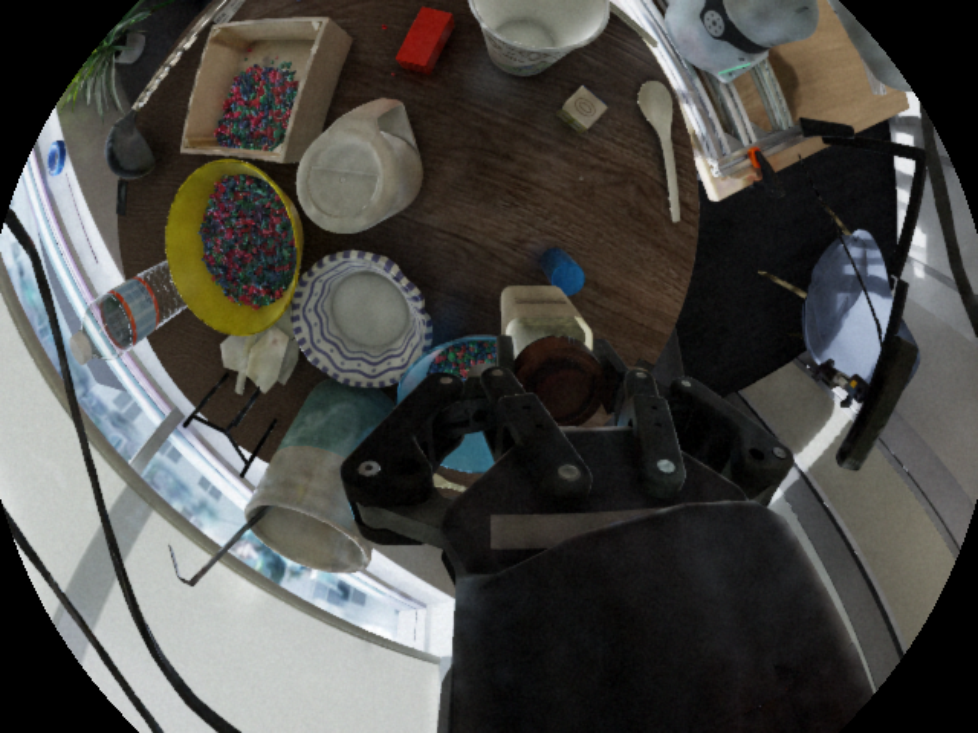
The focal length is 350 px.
How far the fingers are from the water bottle at pixel (121, 330)? A rough figure will do. 0.36 metres
how far is the hand from the red block at pixel (416, 54) at the finger tips
A rough figure will do. 0.27 metres
What side-to-side motion aligns the claw with the cream pitcher? A rough figure will do. Left: 0.13 metres
How far left or right should I steer the arm to line up with the wooden box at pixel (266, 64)? A rough figure will do. Left: 0.25 metres
How far to go forward till I'm level with the wooden box? A rough figure will do. 0.16 metres
I'd like to know the vertical offset, gripper frame, from my fingers' line to the wooden box. A rough figure will do. Up: 0.25 metres
vertical offset, wrist-cam image, gripper line to the cream pitcher
A rough figure will do. Up: 0.09 metres
